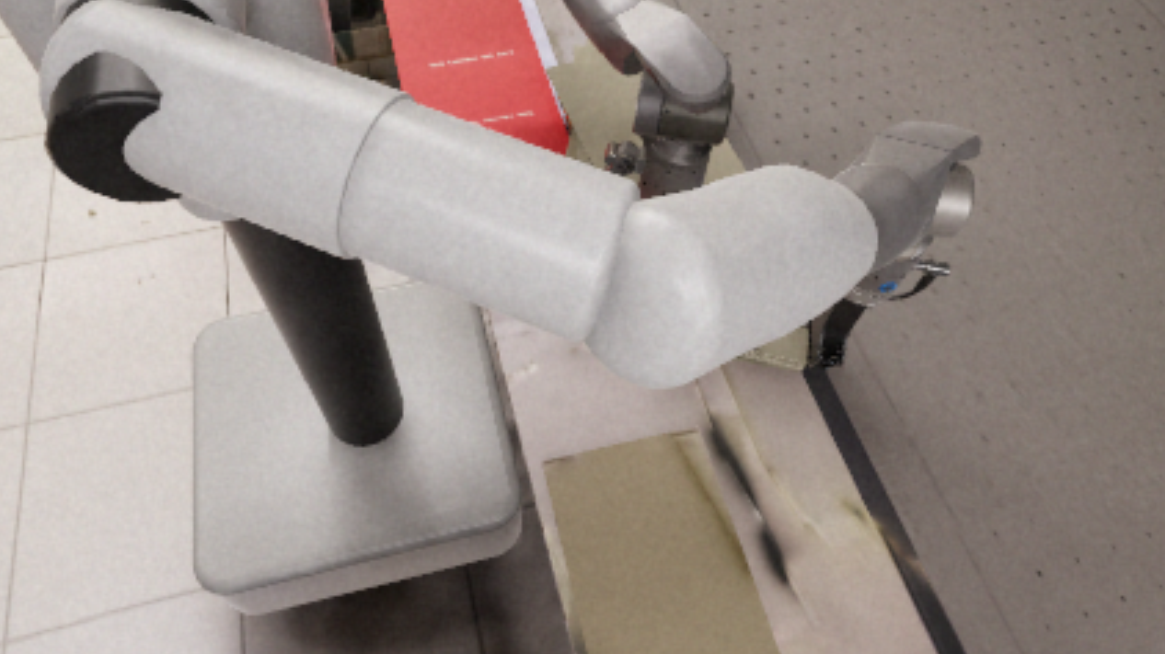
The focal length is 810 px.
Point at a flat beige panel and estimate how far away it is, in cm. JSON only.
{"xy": [619, 531], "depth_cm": 74.0}
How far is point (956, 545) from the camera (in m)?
0.737
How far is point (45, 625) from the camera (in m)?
1.416
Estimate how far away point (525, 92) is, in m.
1.050
